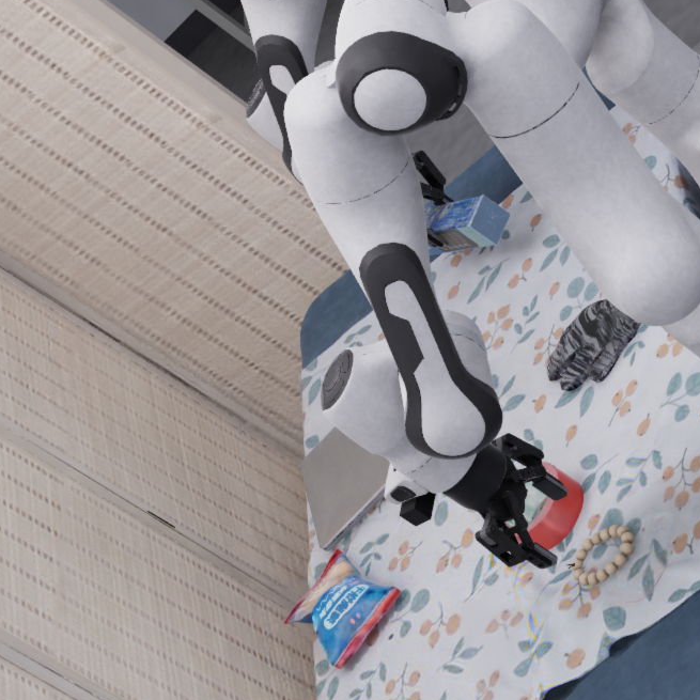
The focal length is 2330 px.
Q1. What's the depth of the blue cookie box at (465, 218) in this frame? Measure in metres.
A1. It's about 3.12 metres away.

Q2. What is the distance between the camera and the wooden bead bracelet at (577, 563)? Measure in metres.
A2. 2.70 metres or so.

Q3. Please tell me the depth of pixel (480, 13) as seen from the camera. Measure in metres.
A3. Close to 2.20 metres.

